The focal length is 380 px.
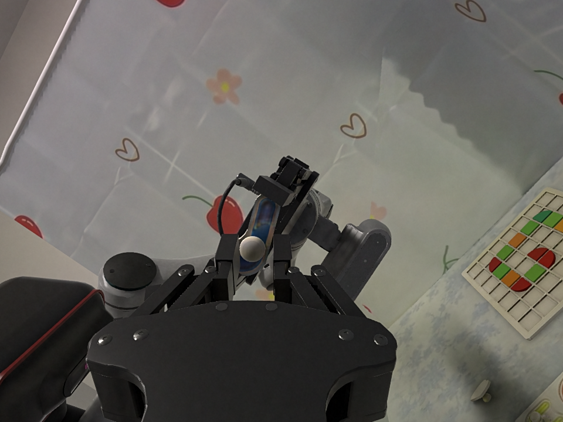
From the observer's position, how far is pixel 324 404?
91 mm

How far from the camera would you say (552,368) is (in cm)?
48.3

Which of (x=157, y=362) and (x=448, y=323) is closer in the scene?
(x=157, y=362)

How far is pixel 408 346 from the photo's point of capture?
0.757 meters

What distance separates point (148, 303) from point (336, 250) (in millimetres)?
267

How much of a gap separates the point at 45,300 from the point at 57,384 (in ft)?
0.227

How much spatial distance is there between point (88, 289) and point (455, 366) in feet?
1.866

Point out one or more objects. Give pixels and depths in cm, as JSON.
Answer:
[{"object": "beige wooden grid board", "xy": [549, 302], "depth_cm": 54.3}]

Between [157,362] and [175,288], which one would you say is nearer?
[157,362]

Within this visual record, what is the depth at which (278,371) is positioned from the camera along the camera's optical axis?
3.90 inches

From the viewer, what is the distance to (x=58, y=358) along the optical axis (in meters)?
0.274

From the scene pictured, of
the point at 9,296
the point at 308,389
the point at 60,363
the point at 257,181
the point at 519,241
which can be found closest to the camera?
the point at 308,389

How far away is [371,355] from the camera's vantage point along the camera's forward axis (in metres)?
0.104

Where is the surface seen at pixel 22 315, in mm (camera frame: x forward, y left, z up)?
(279, 191, -77)

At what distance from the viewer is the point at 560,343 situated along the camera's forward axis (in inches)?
19.46

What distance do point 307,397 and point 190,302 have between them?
0.056 metres

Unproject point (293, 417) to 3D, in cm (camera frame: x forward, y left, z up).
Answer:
(8.8, -0.3, -4.8)

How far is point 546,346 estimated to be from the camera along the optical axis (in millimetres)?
508
